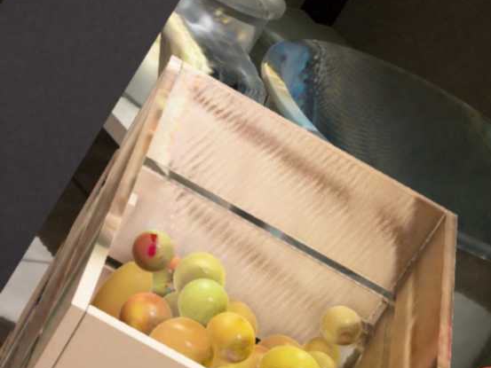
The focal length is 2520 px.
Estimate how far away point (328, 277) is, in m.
2.130
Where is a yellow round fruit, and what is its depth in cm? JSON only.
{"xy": [347, 328], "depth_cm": 209.5}
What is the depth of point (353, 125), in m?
2.463
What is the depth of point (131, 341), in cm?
160.2
